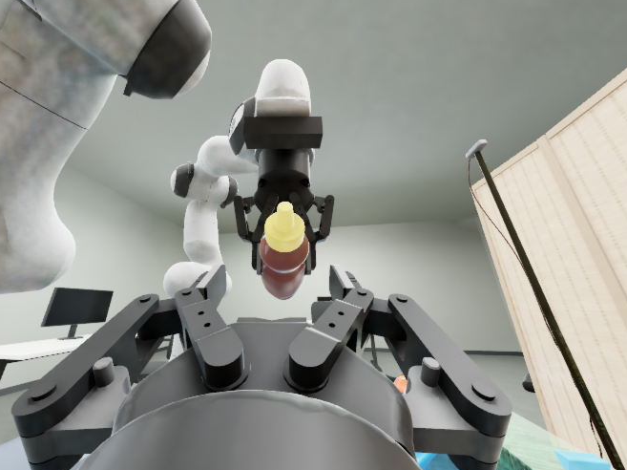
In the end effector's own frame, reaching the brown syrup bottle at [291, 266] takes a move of 1.2 centimetres to the right, 1.6 centimetres down and 5.4 centimetres forward.
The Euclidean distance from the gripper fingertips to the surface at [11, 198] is 30.0 centimetres.
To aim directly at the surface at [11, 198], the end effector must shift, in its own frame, up.
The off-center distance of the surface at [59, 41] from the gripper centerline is 19.9 centimetres to the left.
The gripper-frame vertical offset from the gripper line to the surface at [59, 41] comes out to 19.3 centimetres up.
